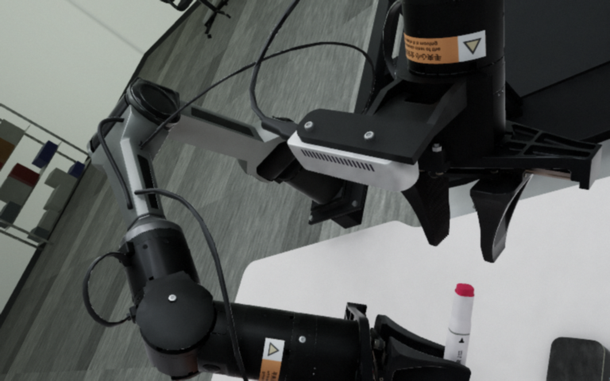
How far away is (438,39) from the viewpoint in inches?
11.08

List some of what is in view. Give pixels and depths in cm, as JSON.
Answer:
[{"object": "white marker pen", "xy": [461, 341], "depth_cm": 39.8}]

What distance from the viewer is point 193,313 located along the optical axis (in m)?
0.386

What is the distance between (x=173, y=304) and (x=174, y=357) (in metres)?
0.039

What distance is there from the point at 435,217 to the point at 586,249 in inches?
10.90

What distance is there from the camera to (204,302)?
39.3 centimetres

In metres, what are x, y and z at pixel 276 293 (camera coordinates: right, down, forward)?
(-0.054, 0.193, 0.949)

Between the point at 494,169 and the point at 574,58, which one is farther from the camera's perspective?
the point at 574,58

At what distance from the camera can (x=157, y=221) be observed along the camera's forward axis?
0.441 metres

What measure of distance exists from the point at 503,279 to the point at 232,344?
371mm

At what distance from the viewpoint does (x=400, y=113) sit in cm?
28.4

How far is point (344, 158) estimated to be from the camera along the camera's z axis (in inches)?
11.29

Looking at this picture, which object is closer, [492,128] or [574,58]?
[492,128]

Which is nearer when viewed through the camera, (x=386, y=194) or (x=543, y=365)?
(x=543, y=365)

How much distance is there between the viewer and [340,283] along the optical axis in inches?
32.55

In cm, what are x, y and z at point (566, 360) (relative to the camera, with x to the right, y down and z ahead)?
(25.4, 16.5, 49.2)

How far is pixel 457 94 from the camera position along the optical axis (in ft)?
0.902

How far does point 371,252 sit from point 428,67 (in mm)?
545
